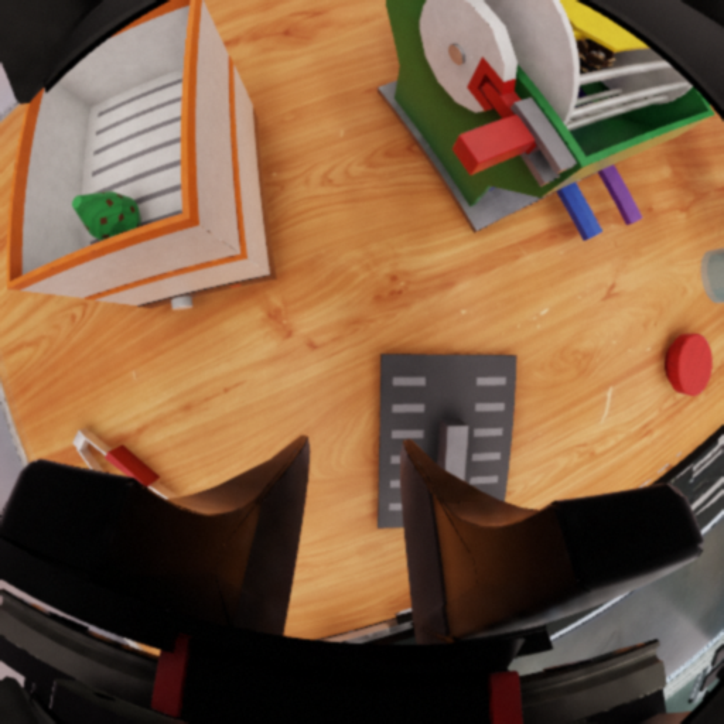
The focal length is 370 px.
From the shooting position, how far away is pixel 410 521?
116 millimetres

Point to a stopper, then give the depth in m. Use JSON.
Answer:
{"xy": [689, 361], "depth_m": 0.254}

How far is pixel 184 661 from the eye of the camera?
0.02 meters

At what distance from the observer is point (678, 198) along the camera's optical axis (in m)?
0.27

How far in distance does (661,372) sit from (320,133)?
382mm

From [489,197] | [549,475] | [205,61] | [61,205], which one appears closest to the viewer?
[205,61]

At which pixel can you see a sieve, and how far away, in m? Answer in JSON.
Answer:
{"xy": [611, 176], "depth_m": 0.219}

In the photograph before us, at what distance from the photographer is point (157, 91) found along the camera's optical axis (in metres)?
0.17

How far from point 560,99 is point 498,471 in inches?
10.19

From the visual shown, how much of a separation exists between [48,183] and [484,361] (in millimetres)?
313

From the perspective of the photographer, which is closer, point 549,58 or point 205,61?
point 549,58

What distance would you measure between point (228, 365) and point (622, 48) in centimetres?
31.4

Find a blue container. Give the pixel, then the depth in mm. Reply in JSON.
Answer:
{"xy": [580, 204], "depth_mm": 233}

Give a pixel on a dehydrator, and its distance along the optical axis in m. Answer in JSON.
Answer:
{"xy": [181, 300], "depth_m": 0.244}

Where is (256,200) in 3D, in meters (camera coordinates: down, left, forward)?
(-0.106, 0.069, 0.222)

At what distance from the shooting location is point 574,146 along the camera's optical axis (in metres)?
0.13

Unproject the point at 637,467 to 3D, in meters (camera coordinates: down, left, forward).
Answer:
(0.104, -0.272, 0.289)

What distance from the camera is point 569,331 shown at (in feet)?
0.92

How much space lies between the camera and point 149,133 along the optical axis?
0.550ft

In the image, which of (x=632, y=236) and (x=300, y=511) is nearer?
(x=300, y=511)

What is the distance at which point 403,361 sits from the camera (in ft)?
0.89
